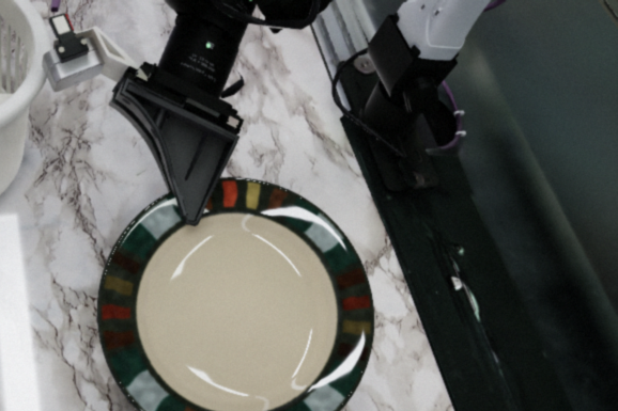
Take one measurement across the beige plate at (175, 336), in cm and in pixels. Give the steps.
Physical span ~ 22.0 cm
Edges: (97, 302), (373, 302)
Span in pixels = 373 - 97 = 276 px
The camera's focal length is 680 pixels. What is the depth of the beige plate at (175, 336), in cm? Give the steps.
Distance = focal length * physical span / span in pixels = 680 * 22.0 / 276 = 54.2 cm
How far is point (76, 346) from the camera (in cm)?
60.3
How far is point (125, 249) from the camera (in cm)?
52.6
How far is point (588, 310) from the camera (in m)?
0.758
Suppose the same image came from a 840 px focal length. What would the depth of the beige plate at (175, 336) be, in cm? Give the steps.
Distance = focal length * physical span / span in pixels = 840 * 22.0 / 276 = 67.0 cm
